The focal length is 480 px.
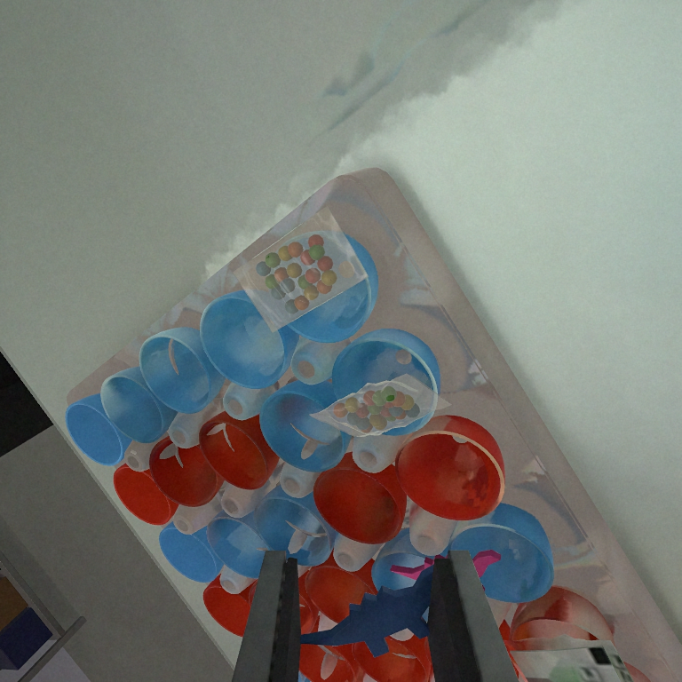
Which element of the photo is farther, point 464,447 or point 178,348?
point 178,348

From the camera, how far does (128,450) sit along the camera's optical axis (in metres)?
0.184

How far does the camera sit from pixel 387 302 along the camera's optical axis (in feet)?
0.427

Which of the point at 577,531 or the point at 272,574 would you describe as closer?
the point at 272,574

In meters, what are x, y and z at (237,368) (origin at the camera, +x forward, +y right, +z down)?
(0.153, -0.033, 0.009)

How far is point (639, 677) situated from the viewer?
0.471 ft

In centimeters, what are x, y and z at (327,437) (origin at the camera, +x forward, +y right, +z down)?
(16.2, -0.5, 3.2)

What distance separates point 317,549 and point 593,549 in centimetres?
9.1

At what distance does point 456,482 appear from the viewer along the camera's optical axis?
146mm

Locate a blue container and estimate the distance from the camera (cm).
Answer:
(188, 344), 15.1 cm

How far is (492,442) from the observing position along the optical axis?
0.423 feet

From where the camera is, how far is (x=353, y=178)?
12.1 centimetres

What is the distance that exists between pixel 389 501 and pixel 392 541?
0.013m

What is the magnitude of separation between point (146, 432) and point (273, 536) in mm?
63

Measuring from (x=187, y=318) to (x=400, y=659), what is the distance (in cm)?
15.5

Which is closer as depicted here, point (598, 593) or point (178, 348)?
point (598, 593)

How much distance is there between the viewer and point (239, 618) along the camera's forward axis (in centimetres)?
21.7

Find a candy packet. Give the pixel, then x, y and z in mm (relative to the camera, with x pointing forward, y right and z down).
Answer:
(386, 408), at (116, 11, 16)

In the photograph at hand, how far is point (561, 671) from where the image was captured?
0.133 metres

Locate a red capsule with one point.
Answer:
(444, 471)
